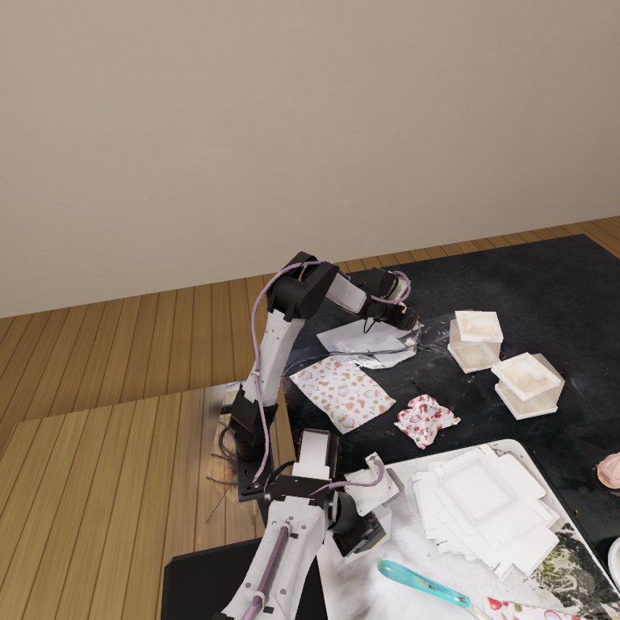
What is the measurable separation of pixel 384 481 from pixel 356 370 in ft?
1.736

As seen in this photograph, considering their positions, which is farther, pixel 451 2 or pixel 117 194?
pixel 117 194

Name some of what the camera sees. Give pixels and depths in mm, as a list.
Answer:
- clear box (474, 356): 1124 mm
- flat festive tissue sheet (350, 395): 1119 mm
- white cardboard box (476, 499): 852 mm

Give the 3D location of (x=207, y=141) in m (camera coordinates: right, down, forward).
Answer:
(-0.539, -0.882, 2.295)

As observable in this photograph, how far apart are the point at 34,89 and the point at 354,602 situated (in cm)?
239.7

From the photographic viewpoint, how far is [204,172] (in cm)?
238.8

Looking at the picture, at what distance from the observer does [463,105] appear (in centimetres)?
242.0

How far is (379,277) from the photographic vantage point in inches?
42.40

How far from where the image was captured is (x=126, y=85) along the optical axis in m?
2.077

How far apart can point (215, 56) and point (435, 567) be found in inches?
86.84

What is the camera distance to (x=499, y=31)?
7.308 feet

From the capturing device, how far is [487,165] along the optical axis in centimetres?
266.8

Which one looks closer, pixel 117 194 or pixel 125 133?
pixel 125 133

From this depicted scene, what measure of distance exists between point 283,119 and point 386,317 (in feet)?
5.120

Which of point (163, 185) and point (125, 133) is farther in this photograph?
point (163, 185)

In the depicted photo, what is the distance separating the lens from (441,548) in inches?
31.31

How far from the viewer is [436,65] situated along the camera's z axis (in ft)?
7.451

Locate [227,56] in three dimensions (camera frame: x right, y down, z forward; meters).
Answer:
(-0.393, -1.205, 2.079)
